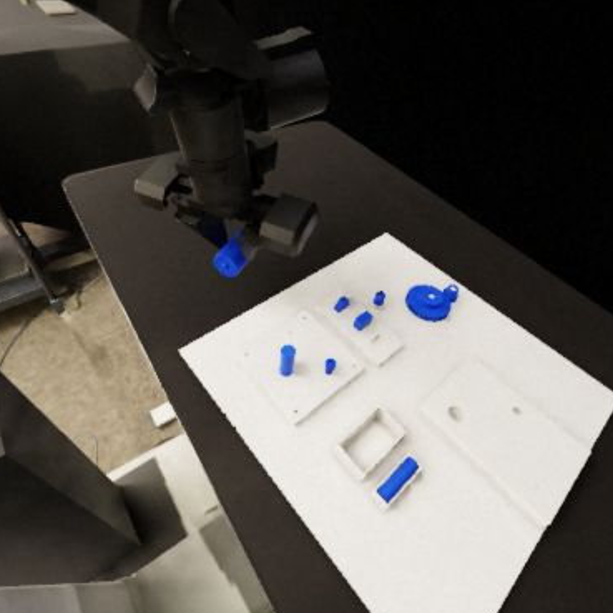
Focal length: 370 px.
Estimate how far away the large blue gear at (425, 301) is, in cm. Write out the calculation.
Real size: about 6.2 cm
Edge pixels: (407, 292), (448, 313)
Apparent size = sqrt((448 - 407)^2 + (313 - 292)^2) = 46 px
Depth = focal length * real size / apparent size = 370 * 6.2 / 46 = 49.9 cm
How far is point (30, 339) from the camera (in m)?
1.388
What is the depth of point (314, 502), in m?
0.349
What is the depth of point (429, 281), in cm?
56.4
